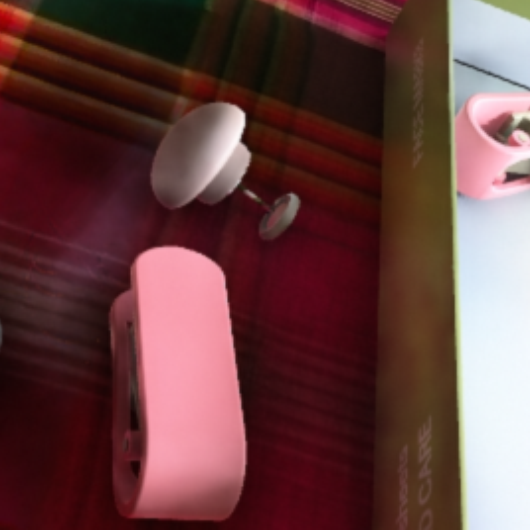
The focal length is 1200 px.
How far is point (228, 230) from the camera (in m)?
0.27
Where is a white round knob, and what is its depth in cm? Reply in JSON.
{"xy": [198, 163], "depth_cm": 24.8}
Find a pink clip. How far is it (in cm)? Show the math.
Location: (178, 299)
Opposite edges: (173, 247), (180, 520)
Span in pixels = √((180 - 173)² + (520 - 247)²) = 273 px
True span ≈ 5.2 cm
Depth = focal length · true span / span in pixels = 1200 · 5.2 / 273 = 22.9 cm
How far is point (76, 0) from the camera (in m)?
0.30
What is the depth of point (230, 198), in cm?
27.4
